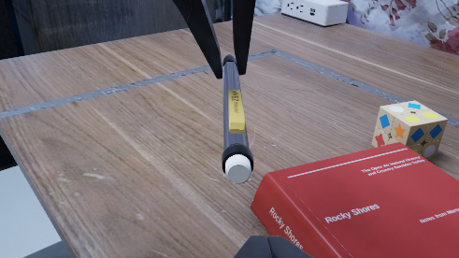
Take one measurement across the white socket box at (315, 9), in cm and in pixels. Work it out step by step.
Actual size: about 15.4 cm
Edge pixels: (282, 1), (346, 17)
Apparent size = sqrt((346 - 282)^2 + (17 - 1)^2) = 66 px
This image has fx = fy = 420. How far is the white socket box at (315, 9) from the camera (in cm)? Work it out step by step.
Depth = focal length * actual size / apparent size = 420 * 15.4 / 66 = 98.0 cm
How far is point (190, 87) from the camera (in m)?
0.612
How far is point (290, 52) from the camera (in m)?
0.757
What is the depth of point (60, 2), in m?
1.772
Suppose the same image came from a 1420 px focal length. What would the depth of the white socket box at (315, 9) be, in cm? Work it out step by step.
Depth = focal length * actual size / apparent size = 1420 * 15.4 / 66 = 331.3 cm
